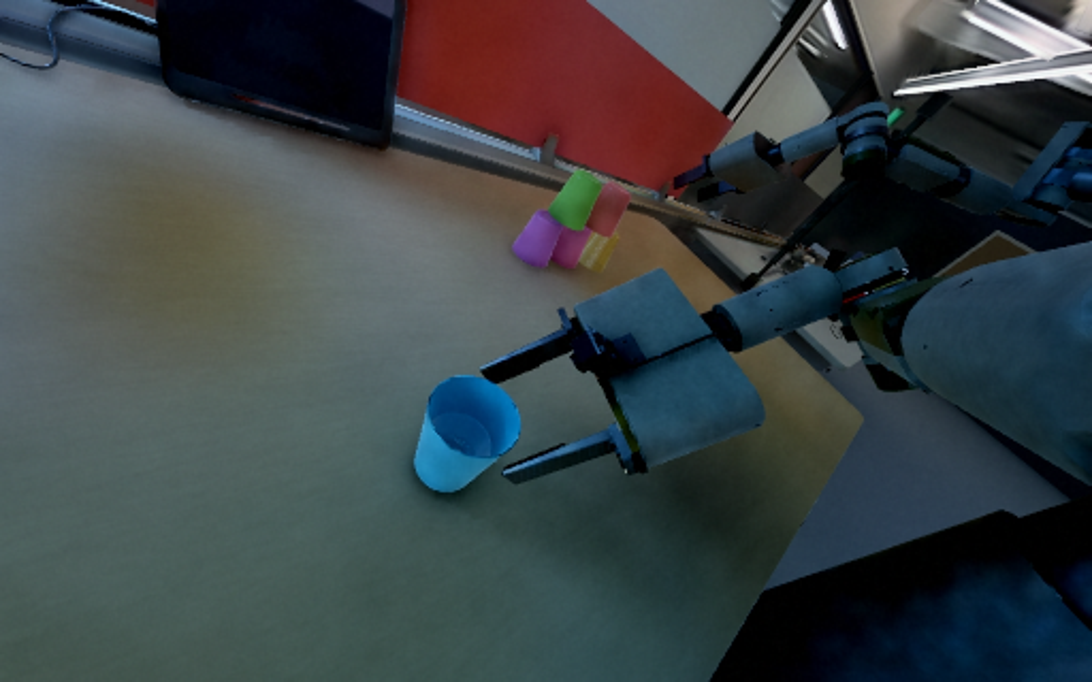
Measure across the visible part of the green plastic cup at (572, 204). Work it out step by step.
Actual size: about 9.5 cm
Endpoints: (563, 224), (589, 172)
Size in the image = sqrt((589 - 563)^2 + (224 - 172)^2) = 58 px
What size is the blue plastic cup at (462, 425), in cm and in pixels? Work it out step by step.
Actual size: about 9.3 cm
Endpoints: (415, 464), (505, 392)
Size in the image = sqrt((505 - 415)^2 + (464 - 392)^2) = 115 px
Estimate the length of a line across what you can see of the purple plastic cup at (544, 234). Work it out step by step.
Actual size: about 9.1 cm
Endpoints: (525, 262), (555, 219)
Size in the image = sqrt((555 - 525)^2 + (262 - 219)^2) = 52 px
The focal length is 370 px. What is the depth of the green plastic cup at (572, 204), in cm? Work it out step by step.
Distance from the camera = focal length * actual size / size in the image = 370 * 9.5 / 58 = 60.6 cm
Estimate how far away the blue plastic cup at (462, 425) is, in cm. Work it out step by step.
Distance from the camera = focal length * actual size / size in the image = 370 * 9.3 / 115 = 29.9 cm
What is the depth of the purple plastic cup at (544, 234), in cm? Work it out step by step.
Distance from the camera = focal length * actual size / size in the image = 370 * 9.1 / 52 = 64.8 cm
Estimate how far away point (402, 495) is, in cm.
29.7
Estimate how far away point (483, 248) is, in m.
0.633
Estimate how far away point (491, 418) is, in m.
0.324
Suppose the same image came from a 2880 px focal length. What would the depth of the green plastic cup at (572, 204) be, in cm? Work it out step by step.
Distance from the camera = focal length * actual size / size in the image = 2880 * 9.5 / 58 = 471.7 cm
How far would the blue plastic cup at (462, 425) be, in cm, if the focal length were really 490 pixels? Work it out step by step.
Distance from the camera = focal length * actual size / size in the image = 490 * 9.3 / 115 = 39.6 cm
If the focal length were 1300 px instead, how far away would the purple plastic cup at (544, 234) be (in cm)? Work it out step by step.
Distance from the camera = focal length * actual size / size in the image = 1300 * 9.1 / 52 = 227.5 cm
